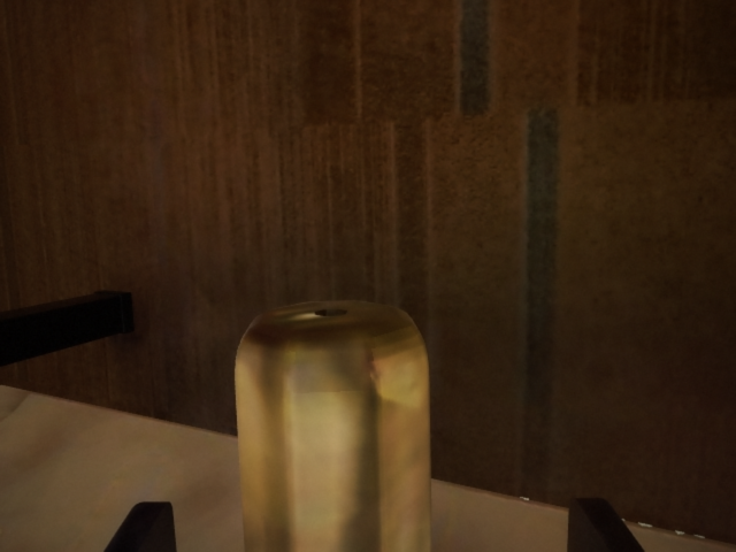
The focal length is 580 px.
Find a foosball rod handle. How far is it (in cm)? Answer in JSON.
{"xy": [342, 378], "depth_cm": 9.0}
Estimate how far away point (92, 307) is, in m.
1.202
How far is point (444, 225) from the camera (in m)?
0.942
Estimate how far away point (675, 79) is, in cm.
76.9
